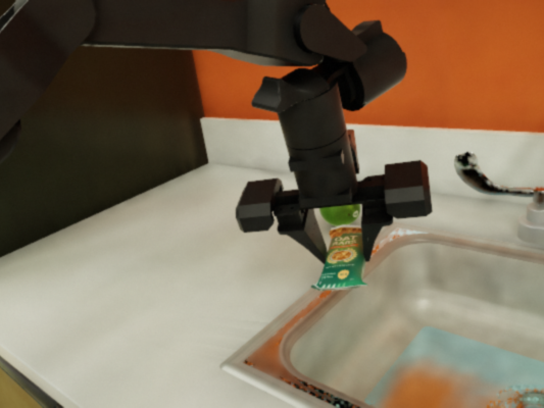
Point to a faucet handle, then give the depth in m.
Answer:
(463,162), 0.669 m

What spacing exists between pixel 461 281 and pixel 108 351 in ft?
1.506

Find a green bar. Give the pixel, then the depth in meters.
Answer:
[342,270], 0.506 meters

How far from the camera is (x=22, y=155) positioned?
84.1 cm

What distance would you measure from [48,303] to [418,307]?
20.02 inches

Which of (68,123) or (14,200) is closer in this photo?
(14,200)

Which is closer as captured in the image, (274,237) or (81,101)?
(274,237)

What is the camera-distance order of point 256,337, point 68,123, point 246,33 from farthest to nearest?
point 68,123 > point 256,337 > point 246,33

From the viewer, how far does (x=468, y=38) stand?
0.726 m

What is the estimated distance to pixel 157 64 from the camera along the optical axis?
1.022 metres

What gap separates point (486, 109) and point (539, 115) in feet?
0.228

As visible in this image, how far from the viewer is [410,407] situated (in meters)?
0.577

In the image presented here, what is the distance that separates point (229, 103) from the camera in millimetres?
1075

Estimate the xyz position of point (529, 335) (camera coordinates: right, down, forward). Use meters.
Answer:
(0.318, 0.162, 0.645)

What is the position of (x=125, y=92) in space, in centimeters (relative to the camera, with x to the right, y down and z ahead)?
(-28.3, -21.5, 97.3)

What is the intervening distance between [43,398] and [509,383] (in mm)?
523

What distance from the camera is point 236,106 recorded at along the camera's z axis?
3.493 feet

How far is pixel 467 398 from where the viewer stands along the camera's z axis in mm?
581

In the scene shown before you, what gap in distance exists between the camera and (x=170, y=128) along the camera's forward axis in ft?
3.512
